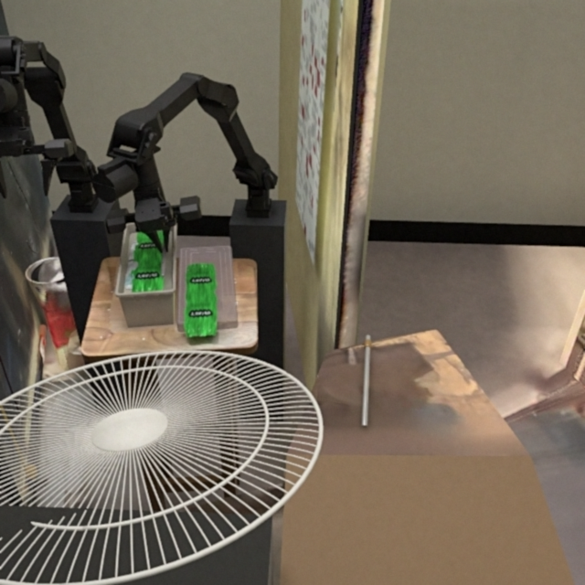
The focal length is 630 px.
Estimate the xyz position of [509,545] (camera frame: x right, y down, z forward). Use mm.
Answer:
(251, 292, 725)

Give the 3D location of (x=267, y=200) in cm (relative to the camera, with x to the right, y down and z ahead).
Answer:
(-6.4, -23.5, 160.8)

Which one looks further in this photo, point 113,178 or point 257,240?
point 257,240

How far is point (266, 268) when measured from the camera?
1.666m

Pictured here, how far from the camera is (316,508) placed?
761mm

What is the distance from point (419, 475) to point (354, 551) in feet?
0.459

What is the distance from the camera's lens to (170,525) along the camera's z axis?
64.8cm

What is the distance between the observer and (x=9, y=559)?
61.5 centimetres

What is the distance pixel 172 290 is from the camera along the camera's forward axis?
120.4 centimetres

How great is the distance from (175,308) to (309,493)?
0.627 meters

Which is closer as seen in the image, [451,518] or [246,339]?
[451,518]

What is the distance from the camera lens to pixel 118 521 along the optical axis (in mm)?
651

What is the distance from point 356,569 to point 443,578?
3.80 inches

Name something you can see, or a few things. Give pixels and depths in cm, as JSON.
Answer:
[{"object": "thin silver rod", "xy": [366, 362], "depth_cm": 95.9}, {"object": "translucent plastic lid", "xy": [224, 261], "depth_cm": 140.9}]

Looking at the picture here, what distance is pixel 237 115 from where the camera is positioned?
4.556 feet

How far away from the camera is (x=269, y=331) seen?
70.61 inches

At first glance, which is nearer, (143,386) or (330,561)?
(330,561)

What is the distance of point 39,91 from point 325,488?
104.4cm
